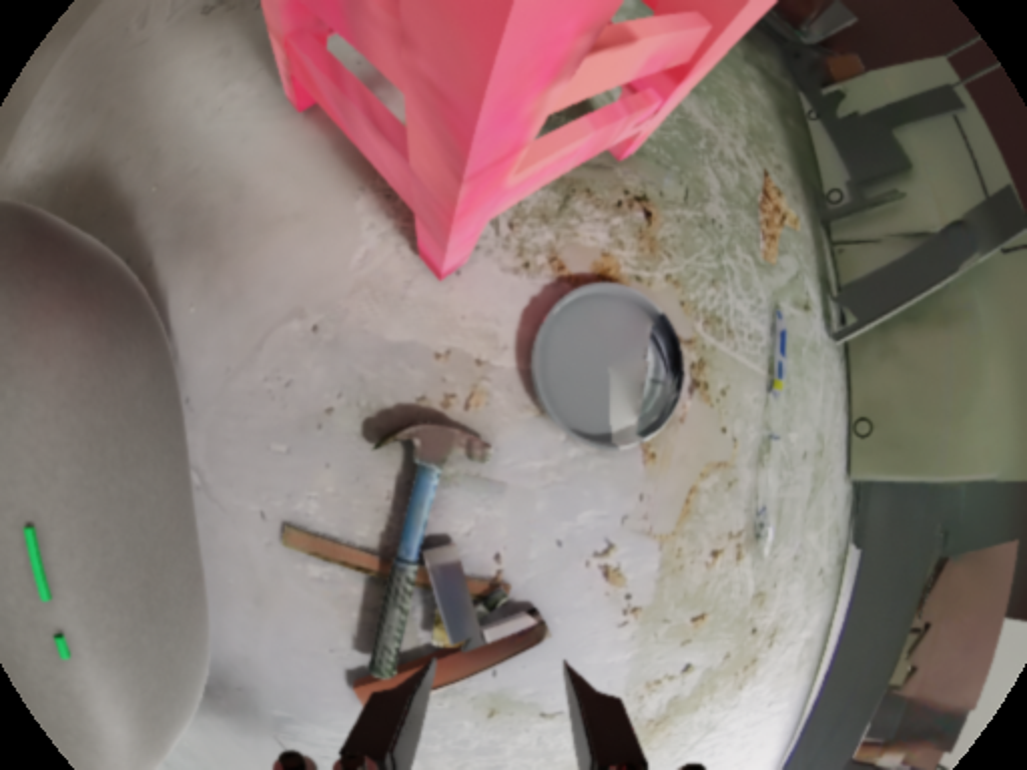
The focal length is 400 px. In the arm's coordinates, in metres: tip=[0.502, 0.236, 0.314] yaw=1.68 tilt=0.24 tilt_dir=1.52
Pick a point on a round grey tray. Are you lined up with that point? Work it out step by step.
Round grey tray: at (636, 353)
Spot straight below the gripper: (442, 499)
Offset right in the picture ≈ 0.210 m
Offset up in the picture ≈ 0.149 m
Picture right, in the arm's axes = (cos(yaw), sin(yaw)) = (cos(1.68), sin(1.68)) = (-0.109, 0.994)
Picture up, in the arm's axes = (-sin(yaw), cos(yaw)) = (-0.994, -0.109)
Move = offset right * picture right + offset up * picture up = 0.210 * (-0.109, 0.994) + 0.149 * (-0.994, -0.109) = (-0.171, 0.192) m
New position = tip + move = (0.502, 0.236) + (-0.171, 0.192) = (0.331, 0.428) m
Length of the move = sqrt((-0.171)^2 + 0.192^2) = 0.257 m
Lined up (within 0.02 m)? 0.257 >= 0.02, so no
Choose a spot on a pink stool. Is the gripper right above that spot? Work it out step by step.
Pink stool: at (454, 157)
Spot straight below the gripper: (442, 499)
Offset right in the picture ≈ -0.010 m (as if seen from straight overhead; perspective puts the point's pixel right of the landing spot)
Offset up in the picture ≈ 0.226 m
Picture right, in the arm's axes = (cos(yaw), sin(yaw)) = (cos(1.68), sin(1.68)) = (-0.109, 0.994)
Picture up, in the arm's axes = (-sin(yaw), cos(yaw)) = (-0.994, -0.109)
Move = offset right * picture right + offset up * picture up = -0.010 * (-0.109, 0.994) + 0.226 * (-0.994, -0.109) = (-0.224, -0.035) m
New position = tip + move = (0.502, 0.236) + (-0.224, -0.035) = (0.278, 0.201) m
Length of the move = sqrt((-0.224)^2 + (-0.035)^2) = 0.227 m
Lined up (within 0.02 m)? 0.227 >= 0.02, so no
